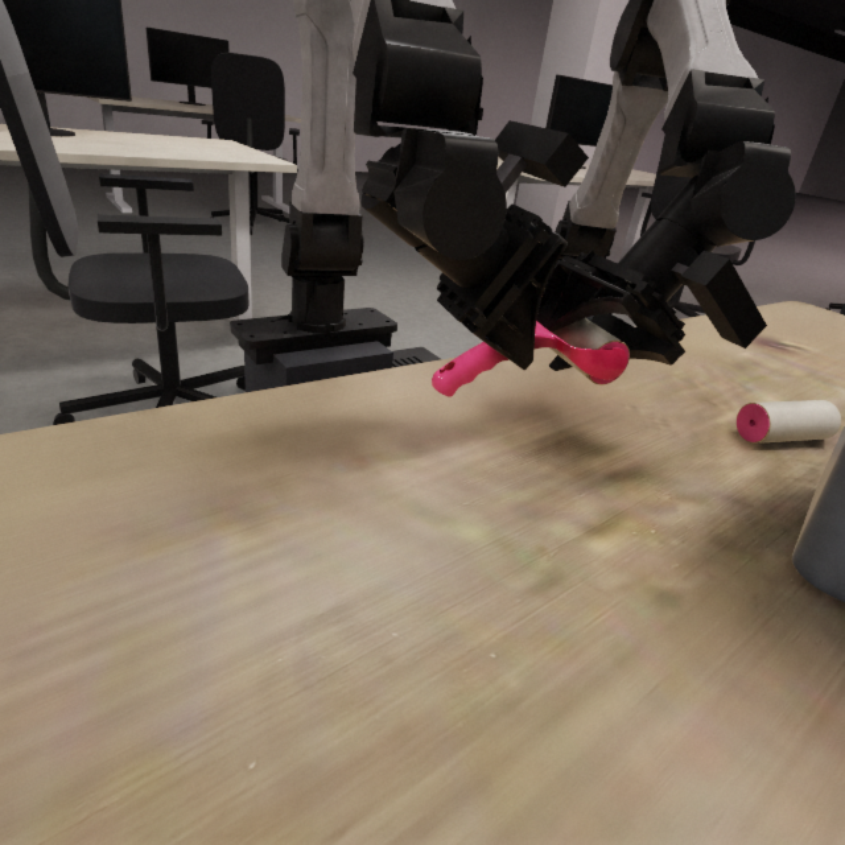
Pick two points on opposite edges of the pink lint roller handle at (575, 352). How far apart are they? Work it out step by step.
Physical span ≈ 8.2 cm
Endpoints: (534, 339), (624, 368)
Apparent span = √((624 − 534)² + (368 − 339)²) = 95 px
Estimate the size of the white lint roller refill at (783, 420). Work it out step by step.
Physical span ≈ 10.7 cm
Endpoints: (737, 424), (840, 417)
Apparent span = √((840 − 737)² + (424 − 417)²) = 103 px
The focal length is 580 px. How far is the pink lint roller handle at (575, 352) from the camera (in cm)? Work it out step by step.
Distance = focal length × physical span ÷ apparent span = 580 × 8.2 ÷ 95 = 50.1 cm
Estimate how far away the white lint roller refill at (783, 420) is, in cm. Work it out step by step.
Distance = focal length × physical span ÷ apparent span = 580 × 10.7 ÷ 103 = 60.3 cm
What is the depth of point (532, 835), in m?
0.259
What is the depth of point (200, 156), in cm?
204.4
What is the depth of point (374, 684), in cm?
31.5
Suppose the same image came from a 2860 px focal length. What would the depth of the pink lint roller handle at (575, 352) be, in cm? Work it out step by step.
Distance = focal length × physical span ÷ apparent span = 2860 × 8.2 ÷ 95 = 246.9 cm
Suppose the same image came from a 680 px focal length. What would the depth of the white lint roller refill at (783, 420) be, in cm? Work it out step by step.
Distance = focal length × physical span ÷ apparent span = 680 × 10.7 ÷ 103 = 70.6 cm
